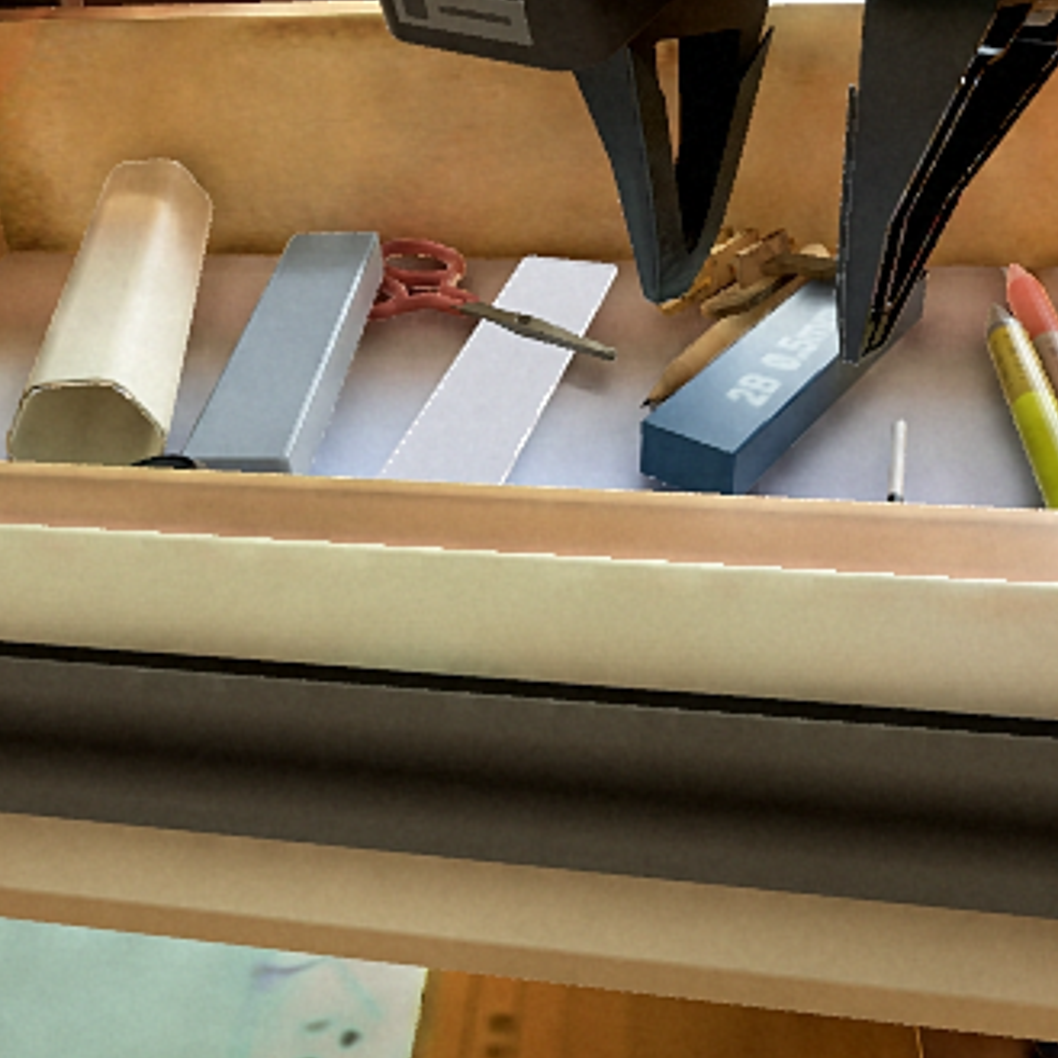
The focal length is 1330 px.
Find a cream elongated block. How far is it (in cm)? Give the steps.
Position in the image: (85, 393)
Opposite edges: (58, 304), (189, 330)
Apparent size = √((189 - 58)² + (330 - 304)²) = 134 px
Actual size ≈ 3.3 cm
Depth = focal length · actual size / apparent size = 1330 · 3.3 / 134 = 32.8 cm
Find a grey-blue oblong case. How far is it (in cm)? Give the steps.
Position in the image: (319, 294)
Opposite edges: (244, 327), (344, 377)
Apparent size = √((344 - 244)² + (377 - 327)²) = 112 px
Actual size ≈ 2.9 cm
Depth = focal length · actual size / apparent size = 1330 · 2.9 / 112 = 34.4 cm
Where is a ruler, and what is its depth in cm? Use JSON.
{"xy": [516, 387], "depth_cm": 33.1}
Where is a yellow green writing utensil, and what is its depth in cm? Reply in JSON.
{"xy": [1024, 377], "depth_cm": 30.4}
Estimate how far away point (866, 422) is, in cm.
31.1
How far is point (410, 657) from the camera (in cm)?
17.5
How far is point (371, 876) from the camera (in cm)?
19.9
